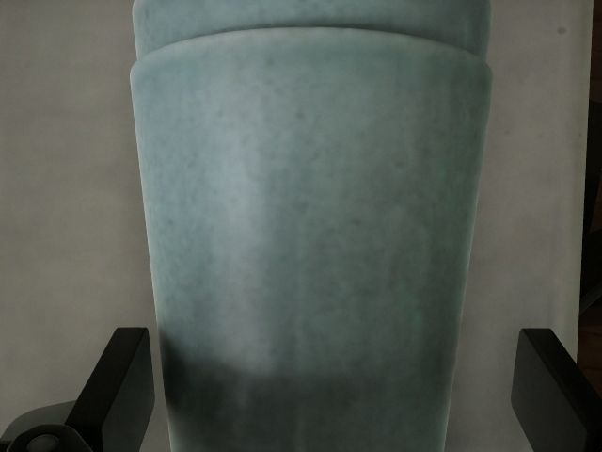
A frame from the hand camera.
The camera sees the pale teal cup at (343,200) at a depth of 12.5 cm.
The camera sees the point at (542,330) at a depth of 14.7 cm.
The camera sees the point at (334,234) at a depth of 12.5 cm.
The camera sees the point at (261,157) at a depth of 12.5 cm.
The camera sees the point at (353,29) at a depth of 12.3 cm.
